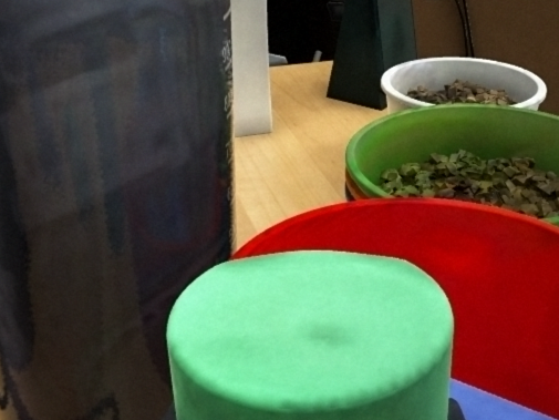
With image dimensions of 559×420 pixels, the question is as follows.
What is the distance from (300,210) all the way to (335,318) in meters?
0.37

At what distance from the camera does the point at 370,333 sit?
124 mm

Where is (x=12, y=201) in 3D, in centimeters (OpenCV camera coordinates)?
(-7.5, -0.2, 26.8)

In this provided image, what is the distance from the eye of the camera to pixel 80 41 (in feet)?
0.80

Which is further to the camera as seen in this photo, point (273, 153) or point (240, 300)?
point (273, 153)

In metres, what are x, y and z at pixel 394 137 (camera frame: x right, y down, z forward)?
(0.055, -0.034, 0.442)

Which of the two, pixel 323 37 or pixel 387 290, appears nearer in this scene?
pixel 387 290

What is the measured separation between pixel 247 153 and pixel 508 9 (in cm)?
59.4

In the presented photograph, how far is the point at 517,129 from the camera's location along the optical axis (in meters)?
0.45

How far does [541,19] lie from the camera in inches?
41.78

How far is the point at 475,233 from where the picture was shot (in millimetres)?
328

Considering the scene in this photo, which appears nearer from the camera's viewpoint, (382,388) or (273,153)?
(382,388)

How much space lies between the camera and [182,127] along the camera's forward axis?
269 mm

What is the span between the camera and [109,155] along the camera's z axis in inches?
10.25

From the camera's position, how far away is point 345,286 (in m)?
0.13

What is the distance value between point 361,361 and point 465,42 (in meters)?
0.96

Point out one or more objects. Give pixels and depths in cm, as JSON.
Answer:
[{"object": "black stand", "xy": [360, 65], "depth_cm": 61.2}]
